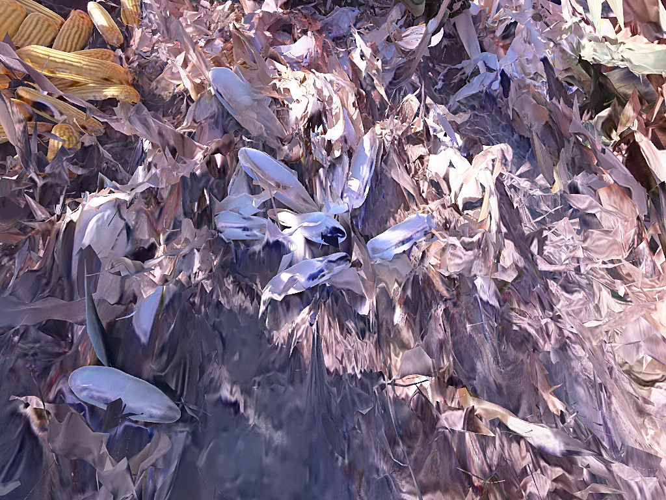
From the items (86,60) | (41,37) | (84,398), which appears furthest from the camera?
(41,37)

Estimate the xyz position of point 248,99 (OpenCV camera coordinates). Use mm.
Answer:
(-202, -357, 578)

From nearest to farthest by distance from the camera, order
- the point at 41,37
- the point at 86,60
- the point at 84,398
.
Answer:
the point at 84,398 → the point at 86,60 → the point at 41,37

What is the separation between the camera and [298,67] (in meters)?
0.71

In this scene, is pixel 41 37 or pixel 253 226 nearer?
pixel 253 226

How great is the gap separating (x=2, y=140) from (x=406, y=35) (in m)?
1.11

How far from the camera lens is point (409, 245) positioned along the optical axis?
24.23 inches

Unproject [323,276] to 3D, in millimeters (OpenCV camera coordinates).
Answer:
(-23, 64, 587)

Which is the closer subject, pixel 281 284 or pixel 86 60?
pixel 281 284

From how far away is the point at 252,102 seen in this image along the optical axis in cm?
57.9

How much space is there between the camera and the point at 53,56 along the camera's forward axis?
62.4 cm

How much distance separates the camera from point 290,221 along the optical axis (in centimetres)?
61.2

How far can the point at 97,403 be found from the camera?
48.0cm

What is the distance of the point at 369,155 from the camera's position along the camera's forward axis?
649 millimetres

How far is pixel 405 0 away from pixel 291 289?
0.76 m

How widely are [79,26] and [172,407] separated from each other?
1152 millimetres

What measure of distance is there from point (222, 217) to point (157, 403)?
0.41 metres

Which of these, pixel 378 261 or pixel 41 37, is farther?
pixel 41 37

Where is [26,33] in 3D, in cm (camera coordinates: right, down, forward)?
(-86.1, -60.7, 68.1)

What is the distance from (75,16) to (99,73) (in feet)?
1.06

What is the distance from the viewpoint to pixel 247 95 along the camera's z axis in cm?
57.7

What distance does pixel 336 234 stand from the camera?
579mm

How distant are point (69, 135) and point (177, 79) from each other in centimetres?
31.6
